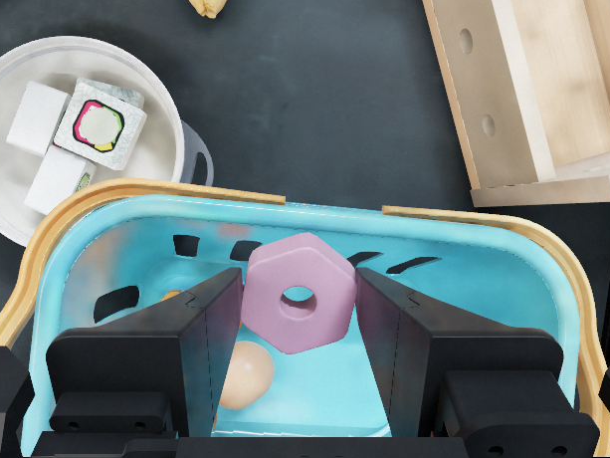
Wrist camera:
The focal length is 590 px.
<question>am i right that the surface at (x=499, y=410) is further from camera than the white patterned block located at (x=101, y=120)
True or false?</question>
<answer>False</answer>
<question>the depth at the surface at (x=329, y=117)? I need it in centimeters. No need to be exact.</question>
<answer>39cm</answer>
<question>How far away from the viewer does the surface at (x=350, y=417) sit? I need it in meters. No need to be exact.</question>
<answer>0.39m</answer>
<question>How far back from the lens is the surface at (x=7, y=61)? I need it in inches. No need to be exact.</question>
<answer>12in</answer>
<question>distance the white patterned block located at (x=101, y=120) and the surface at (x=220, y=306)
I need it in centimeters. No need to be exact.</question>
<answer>20cm</answer>
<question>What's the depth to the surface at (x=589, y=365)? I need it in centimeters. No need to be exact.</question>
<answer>29cm</answer>
